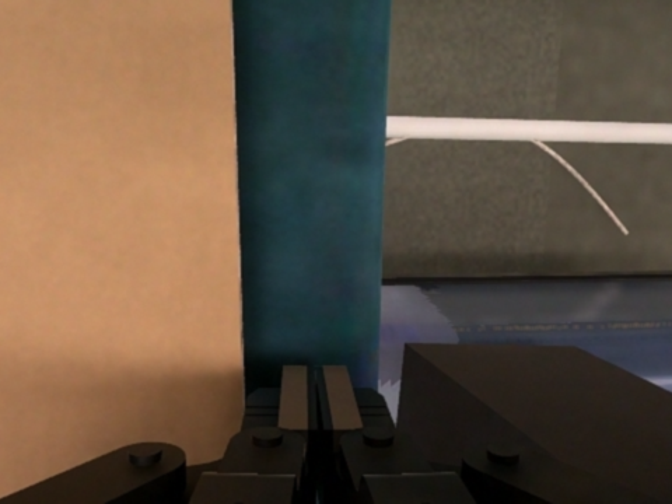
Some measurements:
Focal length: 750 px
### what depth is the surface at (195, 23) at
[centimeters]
approximately 14.0 cm

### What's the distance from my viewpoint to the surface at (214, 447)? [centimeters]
approximately 15.4 cm

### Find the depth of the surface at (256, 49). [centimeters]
approximately 15.3 cm

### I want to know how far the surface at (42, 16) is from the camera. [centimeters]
approximately 13.3 cm

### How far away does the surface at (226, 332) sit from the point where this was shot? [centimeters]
approximately 15.1 cm

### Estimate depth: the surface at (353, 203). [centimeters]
approximately 16.4 cm

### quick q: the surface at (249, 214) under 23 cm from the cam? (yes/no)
yes

